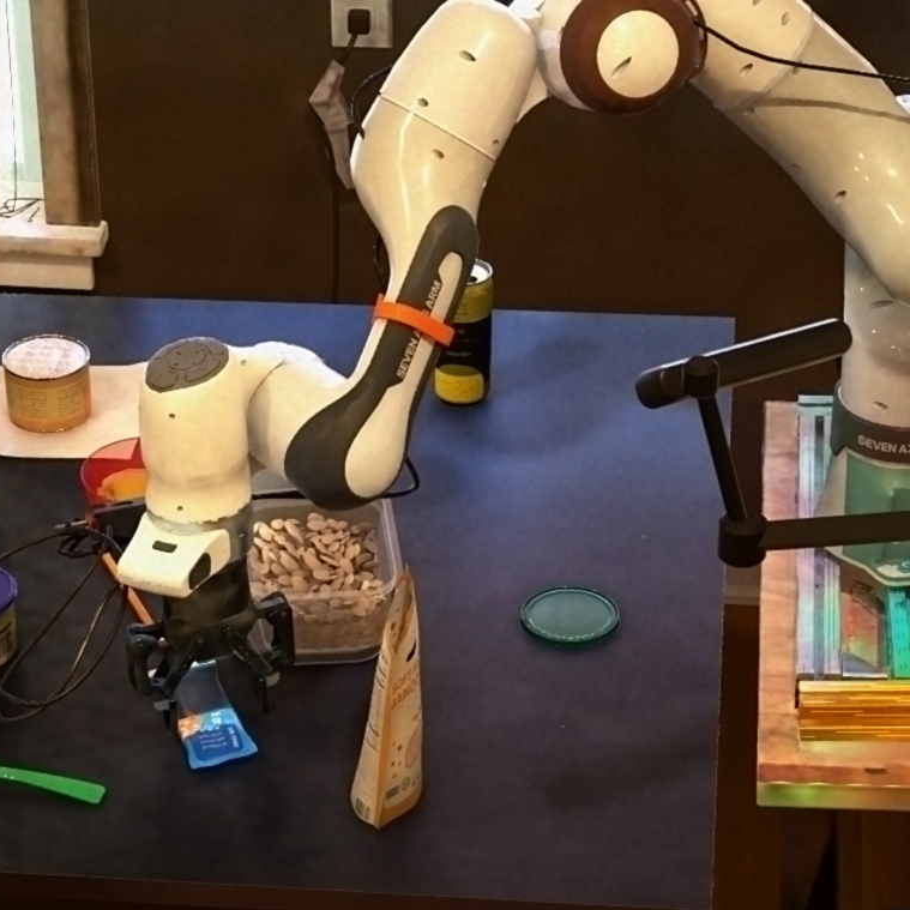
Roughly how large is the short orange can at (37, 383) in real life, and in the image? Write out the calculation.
Physical size ~ 8.3 cm
Endpoints: (6, 386), (90, 380)
Size in the image = sqrt((90 - 6)**2 + (386 - 380)**2) = 84 px
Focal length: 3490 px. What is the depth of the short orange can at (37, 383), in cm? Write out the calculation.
Depth = focal length * physical size / size in the image = 3490 * 8.3 / 84 = 344.8 cm
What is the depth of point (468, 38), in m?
2.79
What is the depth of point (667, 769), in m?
2.93
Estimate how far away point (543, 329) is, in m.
3.54
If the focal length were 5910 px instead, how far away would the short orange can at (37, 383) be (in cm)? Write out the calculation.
Depth = focal length * physical size / size in the image = 5910 * 8.3 / 84 = 584.0 cm
